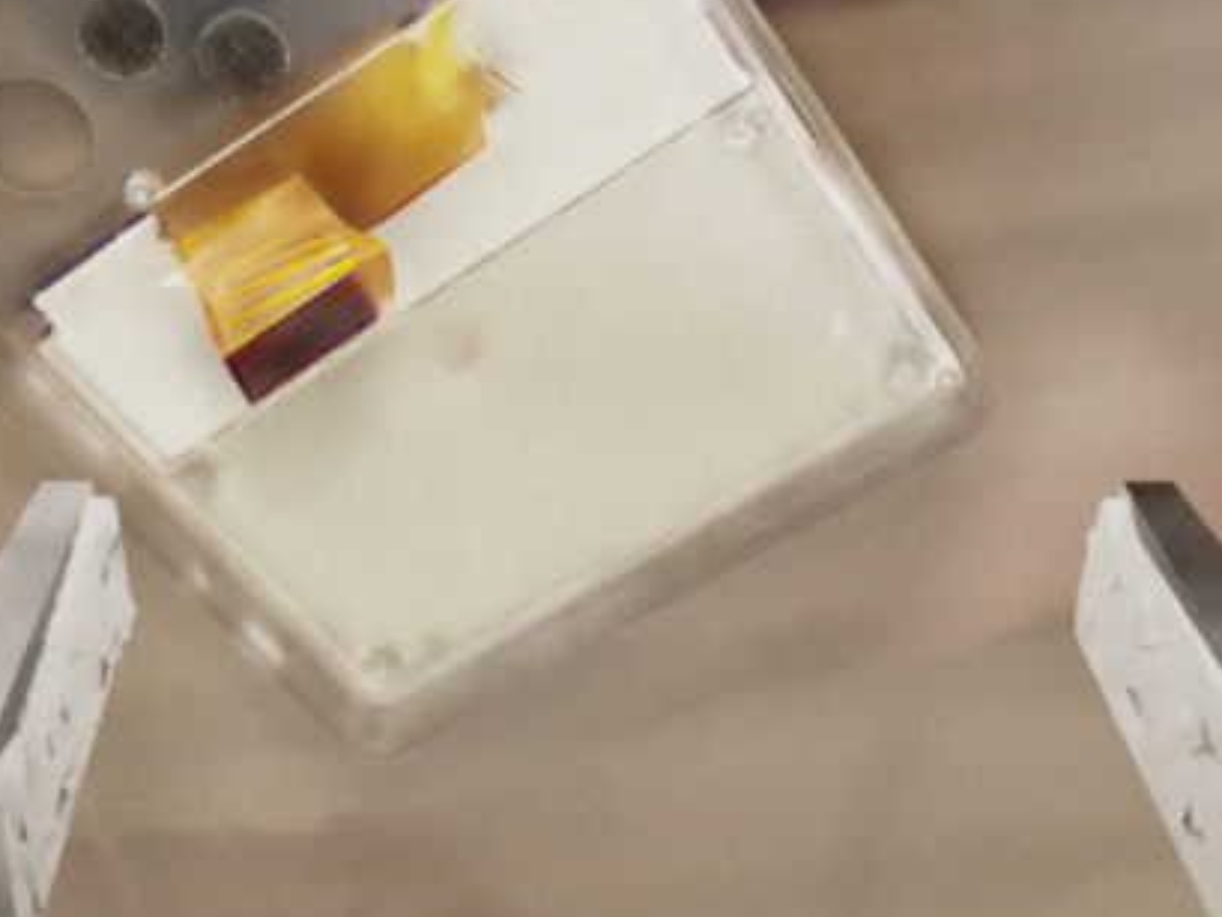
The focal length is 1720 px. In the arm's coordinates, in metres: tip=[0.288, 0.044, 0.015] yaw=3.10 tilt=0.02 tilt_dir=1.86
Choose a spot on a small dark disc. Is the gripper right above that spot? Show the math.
Small dark disc: pixel (252, 64)
Where the gripper would land: (586, 368)
Error right in the picture ≈ -0.033 m
Error up in the picture ≈ 0.035 m
Picture right, in the arm's axes = (cos(yaw), sin(yaw)) = (cos(3.10), sin(3.10)) = (-0.999, 0.042)
Picture up, in the arm's axes = (-sin(yaw), cos(yaw)) = (-0.042, -0.999)
Move = error right × picture right + error up × picture up = -0.033 × (-0.999, 0.042) + 0.035 × (-0.042, -0.999) = (0.031, -0.036) m
Goal = tip + move = (0.288, 0.044) + (0.031, -0.036) = (0.319, 0.008) m
Length of the move = √(0.031² + (-0.036)²) = 0.048 m
Lined up (within 0.02 m)? 0.048 ≥ 0.02, so no
